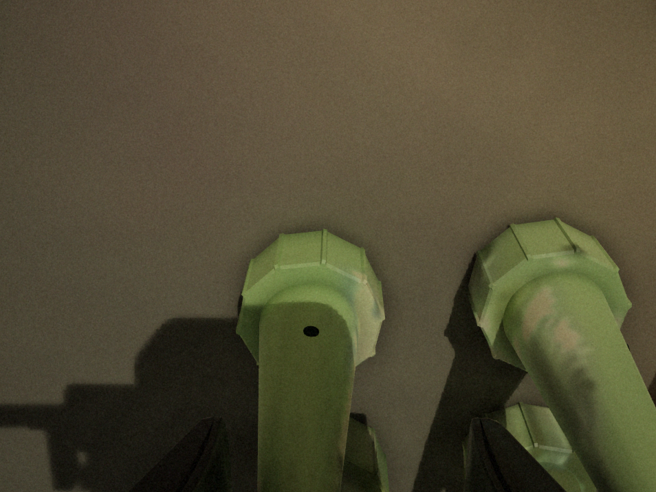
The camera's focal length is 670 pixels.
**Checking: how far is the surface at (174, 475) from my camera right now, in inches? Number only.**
3.2

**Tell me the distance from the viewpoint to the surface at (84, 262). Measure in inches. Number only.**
6.1

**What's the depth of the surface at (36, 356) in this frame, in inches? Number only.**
6.6

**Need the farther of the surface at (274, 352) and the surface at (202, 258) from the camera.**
surface at (202, 258)

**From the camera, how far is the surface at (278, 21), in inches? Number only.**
5.1

